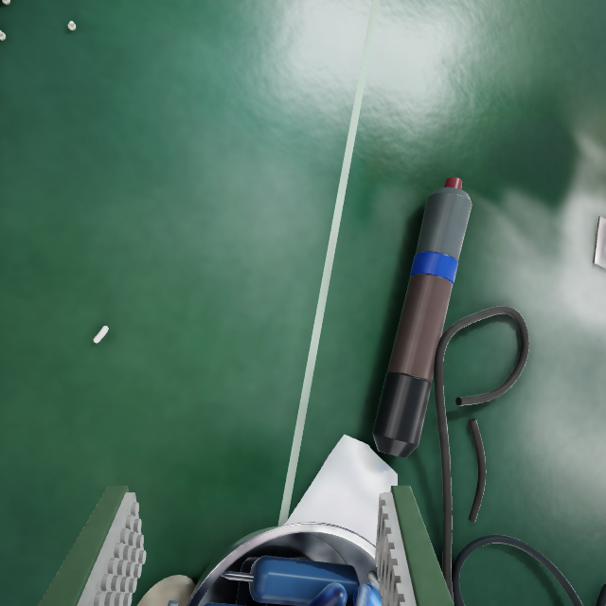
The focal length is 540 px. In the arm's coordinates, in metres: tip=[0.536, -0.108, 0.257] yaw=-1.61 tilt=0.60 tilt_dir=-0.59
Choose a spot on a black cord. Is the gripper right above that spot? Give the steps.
Black cord: pixel (576, 598)
Where the gripper would land: (169, 426)
Error right in the image ≈ 0.307 m
Error up in the image ≈ -0.138 m
Image right, in the arm's axes = (cos(yaw), sin(yaw)) = (cos(-1.61), sin(-1.61)) = (-0.039, -0.999)
Image up, in the arm's axes = (-sin(yaw), cos(yaw)) = (0.999, -0.039)
Move = error right × image right + error up × image up = 0.307 × (-0.039, -0.999) + (-0.138) × (0.999, -0.039) = (-0.150, -0.301) m
Target = tip + move = (0.536, -0.108) + (-0.150, -0.301) = (0.386, -0.409) m
Distance to move = √((-0.150)² + (-0.301)²) = 0.336 m
Lined up (within 0.02 m)? 0.336 ≥ 0.02, so no
